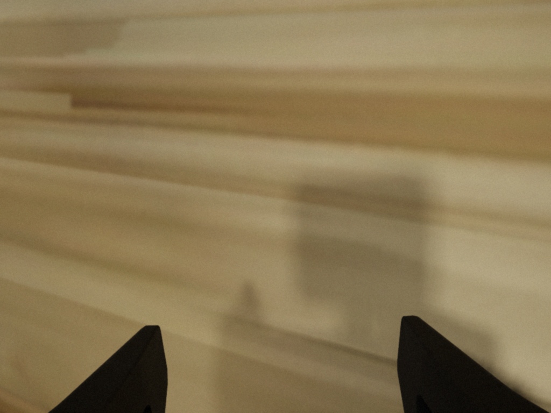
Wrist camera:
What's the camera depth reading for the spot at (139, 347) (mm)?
97 millimeters
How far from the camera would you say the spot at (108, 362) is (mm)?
92 millimeters
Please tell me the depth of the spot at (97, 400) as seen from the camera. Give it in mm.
79 millimeters
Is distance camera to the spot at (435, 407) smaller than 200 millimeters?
yep
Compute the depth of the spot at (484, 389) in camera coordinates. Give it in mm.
78 millimeters
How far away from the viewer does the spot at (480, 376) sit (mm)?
82 millimeters
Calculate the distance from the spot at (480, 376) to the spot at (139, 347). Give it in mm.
55 millimeters
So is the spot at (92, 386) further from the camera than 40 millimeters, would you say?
yep
